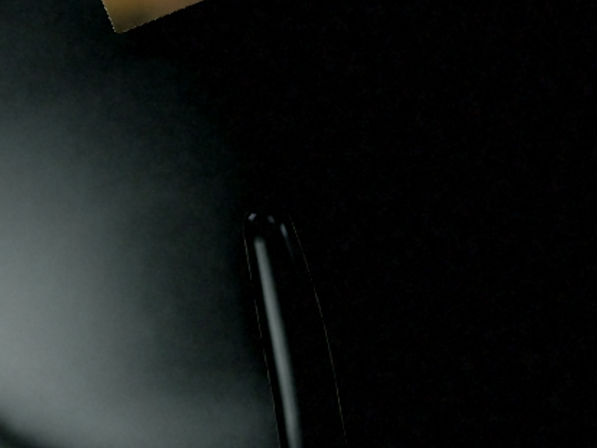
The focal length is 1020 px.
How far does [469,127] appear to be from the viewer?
0.607 feet

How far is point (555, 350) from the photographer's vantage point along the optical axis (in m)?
0.196

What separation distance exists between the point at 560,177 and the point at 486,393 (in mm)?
45

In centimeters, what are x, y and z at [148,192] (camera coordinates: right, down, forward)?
(-2.8, -0.6, 19.1)

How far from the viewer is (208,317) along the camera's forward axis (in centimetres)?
19.7

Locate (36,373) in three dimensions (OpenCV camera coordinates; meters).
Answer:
(-0.051, 0.029, 0.202)

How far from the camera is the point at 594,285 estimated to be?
0.192 meters

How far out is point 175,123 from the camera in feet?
0.615

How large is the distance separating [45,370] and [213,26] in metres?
0.075

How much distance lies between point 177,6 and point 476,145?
0.059m

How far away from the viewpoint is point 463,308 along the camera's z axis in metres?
0.194

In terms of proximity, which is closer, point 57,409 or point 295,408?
point 295,408

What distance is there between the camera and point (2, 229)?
0.194 m

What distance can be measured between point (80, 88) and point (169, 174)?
2.2 cm

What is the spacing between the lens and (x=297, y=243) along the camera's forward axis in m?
0.175

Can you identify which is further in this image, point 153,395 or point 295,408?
point 153,395

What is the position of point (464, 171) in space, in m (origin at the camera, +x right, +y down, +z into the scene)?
(0.031, -0.010, 0.187)

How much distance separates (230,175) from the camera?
18.9 cm

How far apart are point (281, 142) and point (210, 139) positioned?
1.3 centimetres
